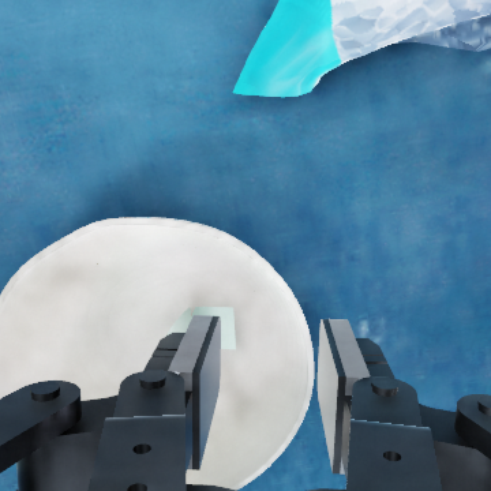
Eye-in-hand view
Query: Does the spot at pixel (10, 244) sit on the left-hand side of the gripper in this picture? Write 1 for yes and 0 for no.
Result: 1
Query: How far should the end effector advance along its axis to be level with the spot at pixel (10, 244) in centimeters? Roughly is fine.
Result: Around 11 cm
